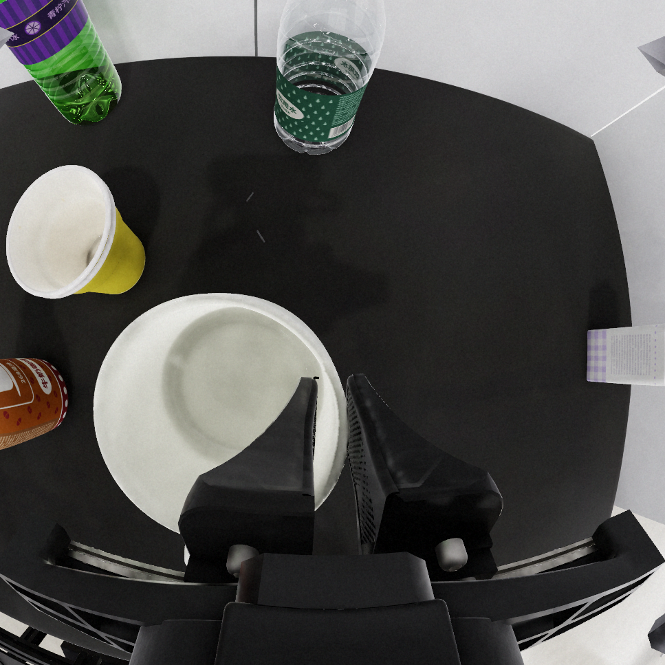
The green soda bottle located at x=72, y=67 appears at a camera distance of six inches.
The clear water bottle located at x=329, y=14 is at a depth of four inches.
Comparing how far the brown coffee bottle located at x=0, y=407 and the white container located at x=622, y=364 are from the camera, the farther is the white container.
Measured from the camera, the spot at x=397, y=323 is ten inches away.
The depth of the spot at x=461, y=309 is ten inches.
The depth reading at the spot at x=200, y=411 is seven inches.
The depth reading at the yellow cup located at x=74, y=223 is seven inches.
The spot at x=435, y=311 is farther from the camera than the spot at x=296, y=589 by nine inches.
